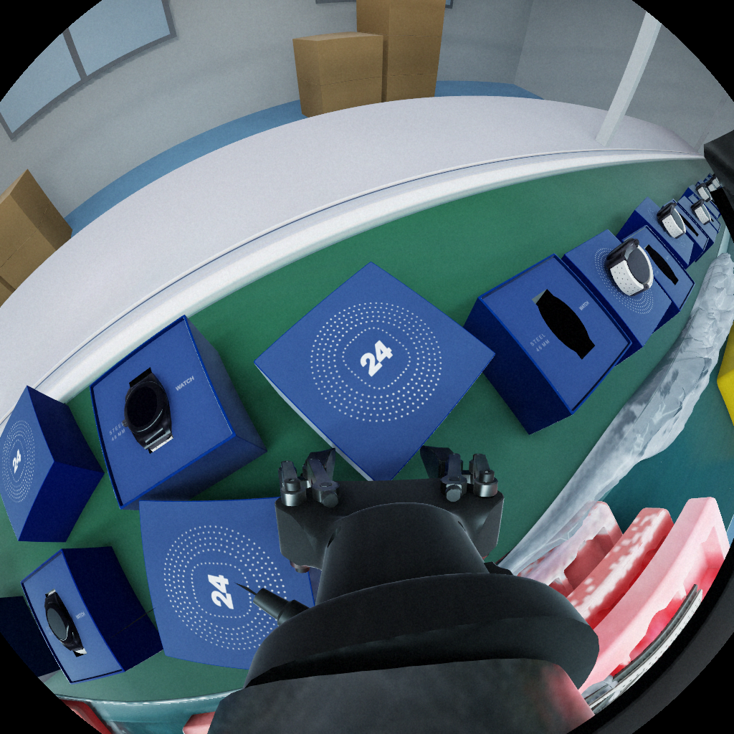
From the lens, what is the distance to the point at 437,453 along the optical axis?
0.598 feet

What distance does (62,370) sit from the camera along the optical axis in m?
0.285

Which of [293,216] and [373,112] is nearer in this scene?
[293,216]

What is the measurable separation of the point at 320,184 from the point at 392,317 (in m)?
0.314

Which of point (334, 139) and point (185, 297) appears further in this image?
point (334, 139)

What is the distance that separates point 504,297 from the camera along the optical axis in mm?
243

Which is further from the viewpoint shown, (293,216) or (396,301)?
(293,216)

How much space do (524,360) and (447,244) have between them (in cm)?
20.3

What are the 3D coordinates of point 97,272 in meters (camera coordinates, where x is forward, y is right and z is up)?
(0.360, -0.440, 0.154)

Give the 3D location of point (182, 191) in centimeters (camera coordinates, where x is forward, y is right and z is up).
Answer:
(42.8, -33.0, 31.3)

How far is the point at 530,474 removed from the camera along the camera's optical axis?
25.2cm

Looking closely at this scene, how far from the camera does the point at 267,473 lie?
0.837 ft

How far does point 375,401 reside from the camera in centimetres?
20.2

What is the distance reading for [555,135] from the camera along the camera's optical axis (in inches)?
22.09

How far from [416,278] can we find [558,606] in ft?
1.107

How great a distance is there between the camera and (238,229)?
0.375m

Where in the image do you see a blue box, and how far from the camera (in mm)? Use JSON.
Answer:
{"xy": [90, 570], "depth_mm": 162}

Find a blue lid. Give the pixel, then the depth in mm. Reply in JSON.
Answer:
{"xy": [413, 358], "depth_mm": 214}

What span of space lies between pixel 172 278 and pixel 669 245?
73.5cm
